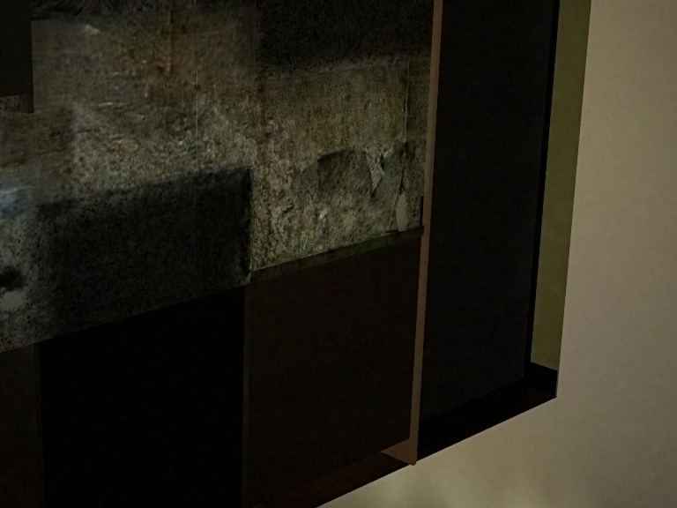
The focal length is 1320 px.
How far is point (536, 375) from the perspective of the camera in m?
5.61

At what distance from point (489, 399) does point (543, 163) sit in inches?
37.59

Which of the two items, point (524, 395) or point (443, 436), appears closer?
point (443, 436)

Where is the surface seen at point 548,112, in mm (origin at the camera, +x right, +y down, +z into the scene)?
(809, -545, 5099)

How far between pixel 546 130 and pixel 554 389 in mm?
1140

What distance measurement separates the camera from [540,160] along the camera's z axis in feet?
16.86

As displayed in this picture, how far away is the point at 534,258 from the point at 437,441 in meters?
0.83

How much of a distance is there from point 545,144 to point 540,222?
31.9 centimetres

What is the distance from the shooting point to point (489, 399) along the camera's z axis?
17.278 feet

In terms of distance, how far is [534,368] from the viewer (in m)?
5.61

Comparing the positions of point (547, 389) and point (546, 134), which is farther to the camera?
point (547, 389)

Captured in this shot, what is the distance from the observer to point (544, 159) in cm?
515.1

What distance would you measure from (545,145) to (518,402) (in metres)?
1.07

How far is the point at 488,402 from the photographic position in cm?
526.6

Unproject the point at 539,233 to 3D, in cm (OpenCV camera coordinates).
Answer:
(79.4, -8.2, 524.5)

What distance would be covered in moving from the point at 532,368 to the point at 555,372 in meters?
0.12

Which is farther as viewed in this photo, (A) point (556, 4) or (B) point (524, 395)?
(B) point (524, 395)

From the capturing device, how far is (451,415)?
5102 mm

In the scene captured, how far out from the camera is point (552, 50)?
16.474 feet

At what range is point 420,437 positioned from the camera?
498.8 centimetres

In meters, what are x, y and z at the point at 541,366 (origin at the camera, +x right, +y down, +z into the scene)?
(0.856, 0.474, 5.582)
